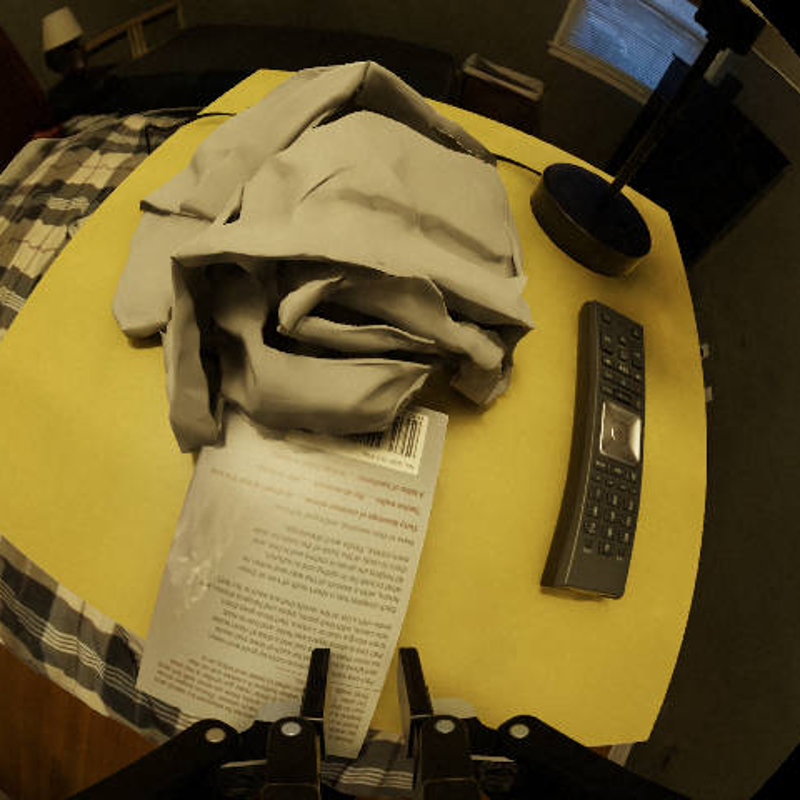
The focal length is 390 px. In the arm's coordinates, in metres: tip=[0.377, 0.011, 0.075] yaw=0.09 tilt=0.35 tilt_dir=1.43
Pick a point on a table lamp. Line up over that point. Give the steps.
Table lamp: at (584, 197)
Going straight down, the gripper lands at: (358, 651)
Error right in the picture ~ 0.194 m
Error up in the picture ~ 0.306 m
Picture right, in the arm's axes = (cos(yaw), sin(yaw)) = (cos(0.09), sin(0.09)) = (0.996, 0.090)
Picture up, in the arm's axes = (-sin(yaw), cos(yaw)) = (-0.090, 0.996)
Move = error right * picture right + error up * picture up = 0.194 * (0.996, 0.090) + 0.306 * (-0.090, 0.996) = (0.166, 0.322) m
New position = tip + move = (0.377, 0.011) + (0.166, 0.322) = (0.543, 0.333) m
Distance to move = sqrt(0.166**2 + 0.322**2) = 0.362 m
Lined up already (within 0.02 m)? 0.362 >= 0.02, so no
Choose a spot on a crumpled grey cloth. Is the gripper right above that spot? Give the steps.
Crumpled grey cloth: at (360, 195)
Going straight down, the gripper lands at: (358, 651)
Error right in the picture ~ -0.005 m
Error up in the picture ~ 0.173 m
Picture right, in the arm's axes = (cos(yaw), sin(yaw)) = (cos(0.09), sin(0.09)) = (0.996, 0.090)
Picture up, in the arm's axes = (-sin(yaw), cos(yaw)) = (-0.090, 0.996)
Move = error right * picture right + error up * picture up = -0.005 * (0.996, 0.090) + 0.173 * (-0.090, 0.996) = (-0.021, 0.172) m
New position = tip + move = (0.377, 0.011) + (-0.021, 0.172) = (0.356, 0.183) m
Distance to move = sqrt((-0.021)**2 + 0.172**2) = 0.173 m
Lined up (within 0.02 m)? 0.173 >= 0.02, so no
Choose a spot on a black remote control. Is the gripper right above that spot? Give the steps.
Black remote control: at (592, 555)
Going straight down, the gripper lands at: (358, 651)
Error right in the picture ~ 0.124 m
Error up in the picture ~ 0.032 m
Picture right, in the arm's axes = (cos(yaw), sin(yaw)) = (cos(0.09), sin(0.09)) = (0.996, 0.090)
Picture up, in the arm's axes = (-sin(yaw), cos(yaw)) = (-0.090, 0.996)
Move = error right * picture right + error up * picture up = 0.124 * (0.996, 0.090) + 0.032 * (-0.090, 0.996) = (0.121, 0.043) m
New position = tip + move = (0.377, 0.011) + (0.121, 0.043) = (0.498, 0.054) m
Distance to move = sqrt(0.121**2 + 0.043**2) = 0.128 m
Lined up (within 0.02 m)? 0.128 >= 0.02, so no
